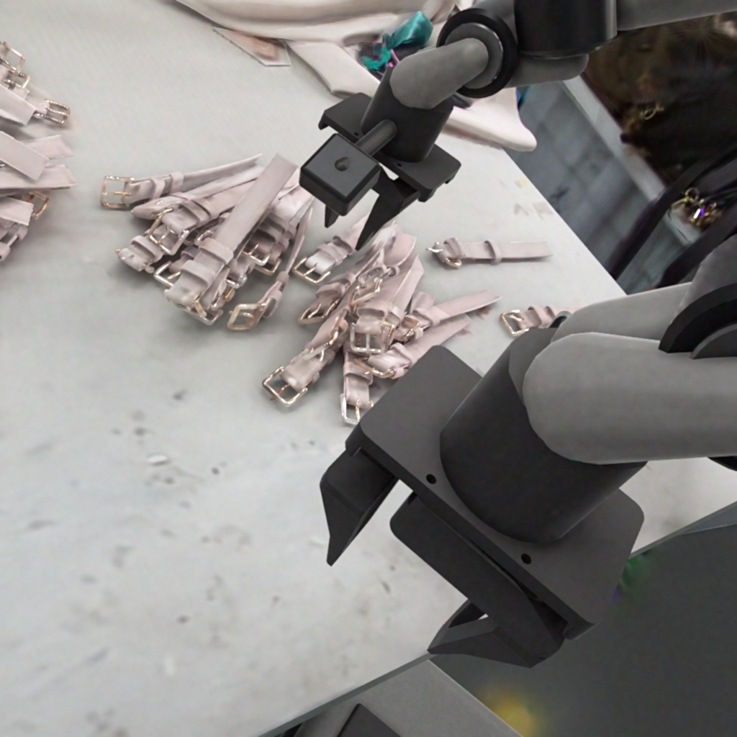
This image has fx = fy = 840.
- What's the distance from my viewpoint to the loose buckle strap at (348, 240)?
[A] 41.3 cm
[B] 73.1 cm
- B
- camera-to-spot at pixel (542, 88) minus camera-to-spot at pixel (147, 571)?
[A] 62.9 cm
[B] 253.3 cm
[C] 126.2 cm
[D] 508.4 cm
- C
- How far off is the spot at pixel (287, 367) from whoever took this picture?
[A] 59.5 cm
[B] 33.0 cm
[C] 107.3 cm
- A
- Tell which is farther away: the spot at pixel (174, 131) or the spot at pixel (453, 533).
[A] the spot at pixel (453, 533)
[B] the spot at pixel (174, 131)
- B
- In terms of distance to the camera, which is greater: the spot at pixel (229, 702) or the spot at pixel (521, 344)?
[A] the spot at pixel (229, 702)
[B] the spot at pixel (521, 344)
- A
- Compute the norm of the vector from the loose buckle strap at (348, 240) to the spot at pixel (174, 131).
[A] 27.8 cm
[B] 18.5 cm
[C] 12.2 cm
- B
